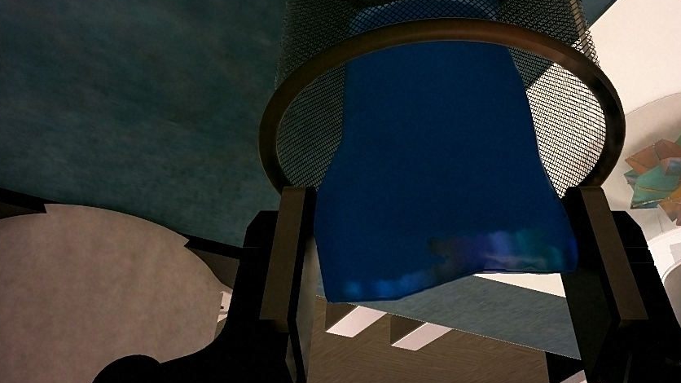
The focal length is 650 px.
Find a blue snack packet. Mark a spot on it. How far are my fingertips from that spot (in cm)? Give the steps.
Where the fingertips would meet: pixel (440, 222), depth ≈ 14.9 cm
Blue snack packet: pixel (387, 215), depth ≈ 13.7 cm
Forward = object depth − fingertip depth = 13.7 − 14.9 = -1.2 cm
Right of the fingertips ≈ -1.2 cm
Down from the fingertips ≈ -0.2 cm
Straight-line distance = √(forward² + right² + down²) = √((-1.2)² + (-1.2)² + (-0.2)²) = 1.7 cm
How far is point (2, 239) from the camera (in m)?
0.352
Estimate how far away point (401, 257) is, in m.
0.130
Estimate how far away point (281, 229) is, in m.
0.133
